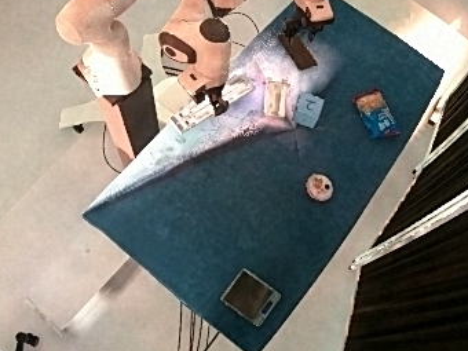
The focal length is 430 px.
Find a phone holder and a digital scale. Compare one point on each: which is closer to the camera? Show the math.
Phone holder: pixel (278, 101), depth ≈ 125.2 cm
Digital scale: pixel (249, 291), depth ≈ 107.4 cm
Depths: 107.4 < 125.2
Closer to the camera: digital scale
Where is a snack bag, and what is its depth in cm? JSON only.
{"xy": [375, 110], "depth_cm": 123.8}
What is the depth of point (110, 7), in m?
0.979
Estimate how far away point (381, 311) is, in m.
1.352
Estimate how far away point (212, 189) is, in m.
1.196
